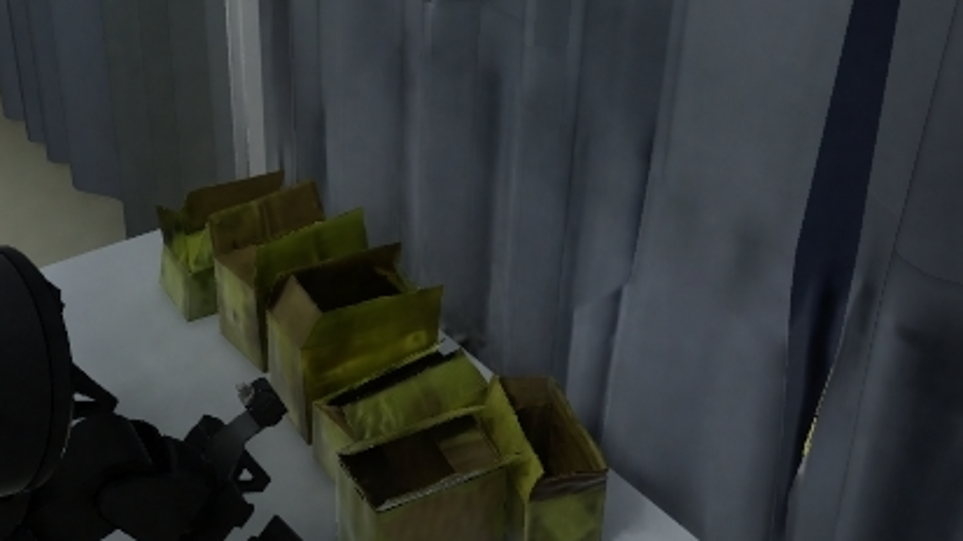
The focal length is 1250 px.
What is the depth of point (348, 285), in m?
1.39
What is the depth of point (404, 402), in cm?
126.1
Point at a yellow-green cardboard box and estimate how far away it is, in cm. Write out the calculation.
Position in the image: (397, 509)
Endpoints: (338, 528), (505, 472)
Apparent span = sqrt((505 - 338)^2 + (528 - 472)^2) = 176 px
Actual span ≈ 17.2 cm
Depth = focal length * actual span / apparent span = 1250 * 17.2 / 176 = 122.2 cm
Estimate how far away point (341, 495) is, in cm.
119.3
